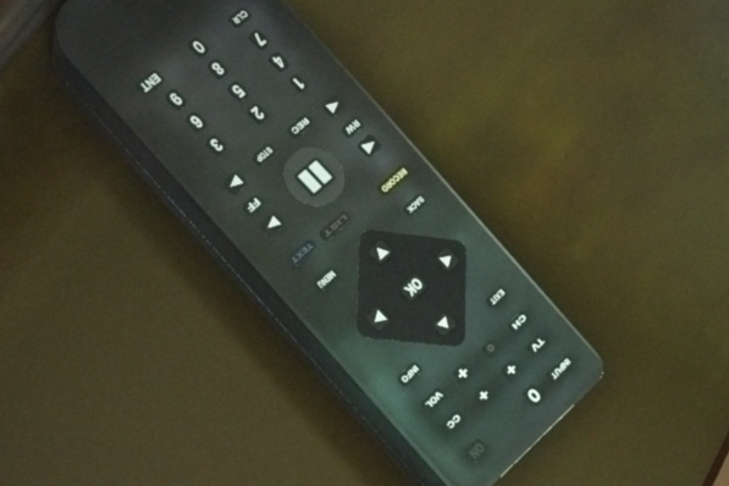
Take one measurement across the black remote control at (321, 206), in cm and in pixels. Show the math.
Actual span ≈ 5.8 cm
Edges: (235, 282), (404, 134)
Span in pixels = √((404 − 235)² + (282 − 134)²) = 225 px
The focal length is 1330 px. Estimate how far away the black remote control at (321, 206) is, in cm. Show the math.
Depth = focal length × actual span ÷ span in pixels = 1330 × 5.8 ÷ 225 = 34.3 cm
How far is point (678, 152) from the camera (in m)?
0.399
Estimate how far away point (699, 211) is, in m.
0.396
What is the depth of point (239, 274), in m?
0.334
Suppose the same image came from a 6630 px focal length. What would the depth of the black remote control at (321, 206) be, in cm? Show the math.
Depth = focal length × actual span ÷ span in pixels = 6630 × 5.8 ÷ 225 = 170.9 cm
